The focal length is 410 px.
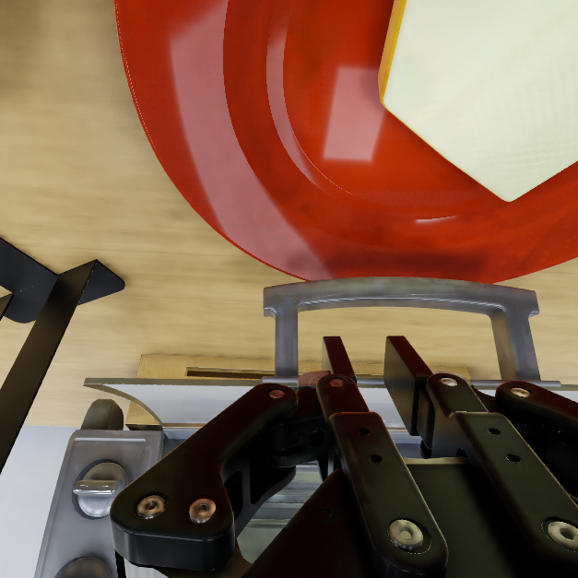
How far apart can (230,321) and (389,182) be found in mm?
171

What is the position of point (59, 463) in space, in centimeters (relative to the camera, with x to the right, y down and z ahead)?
(-32.1, 24.2, 55.8)

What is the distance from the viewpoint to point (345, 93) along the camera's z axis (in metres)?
0.169

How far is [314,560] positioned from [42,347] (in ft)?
0.692

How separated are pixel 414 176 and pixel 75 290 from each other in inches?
8.13

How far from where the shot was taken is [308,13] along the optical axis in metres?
0.145

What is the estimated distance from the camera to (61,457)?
562 millimetres

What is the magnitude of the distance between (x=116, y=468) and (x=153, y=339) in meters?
0.103

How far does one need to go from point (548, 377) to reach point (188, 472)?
0.418 meters

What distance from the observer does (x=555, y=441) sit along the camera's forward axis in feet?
0.381

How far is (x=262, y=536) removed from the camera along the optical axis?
0.467m

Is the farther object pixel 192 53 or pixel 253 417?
pixel 192 53

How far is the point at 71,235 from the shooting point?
24.4cm

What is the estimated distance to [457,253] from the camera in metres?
0.234

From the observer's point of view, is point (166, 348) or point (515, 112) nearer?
point (515, 112)

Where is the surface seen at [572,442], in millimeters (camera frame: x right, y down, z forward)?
(75, 40, 112)

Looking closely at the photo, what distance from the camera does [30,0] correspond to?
144mm

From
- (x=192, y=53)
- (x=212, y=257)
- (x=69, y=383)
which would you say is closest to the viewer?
(x=192, y=53)

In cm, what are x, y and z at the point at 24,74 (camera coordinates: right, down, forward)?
(-11.1, -9.0, 16.5)

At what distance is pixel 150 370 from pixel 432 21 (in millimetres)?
326

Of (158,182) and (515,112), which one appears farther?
(158,182)

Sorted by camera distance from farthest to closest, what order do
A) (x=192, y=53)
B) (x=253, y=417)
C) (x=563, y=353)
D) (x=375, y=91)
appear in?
(x=563, y=353)
(x=375, y=91)
(x=192, y=53)
(x=253, y=417)

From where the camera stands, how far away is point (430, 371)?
0.448 ft
